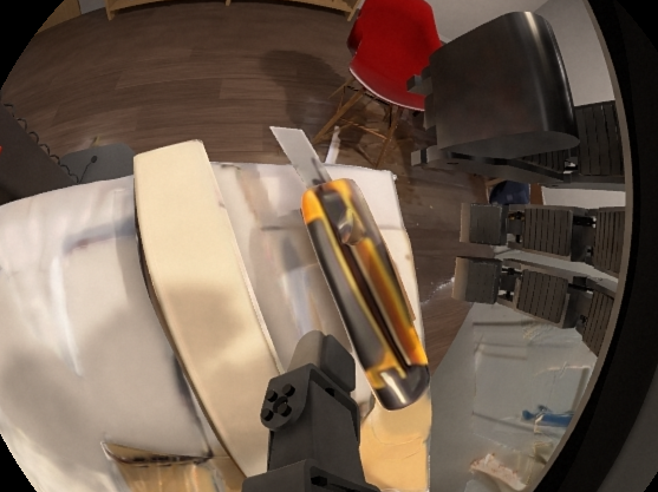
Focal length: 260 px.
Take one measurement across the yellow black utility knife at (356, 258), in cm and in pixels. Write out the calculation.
Physical span ~ 4.4 cm
Endpoints: (322, 272), (386, 248)
Span in pixels = sqrt((386 - 322)**2 + (272 - 248)**2) = 68 px
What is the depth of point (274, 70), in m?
1.327
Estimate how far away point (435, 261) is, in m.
1.481
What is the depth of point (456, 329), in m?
1.463
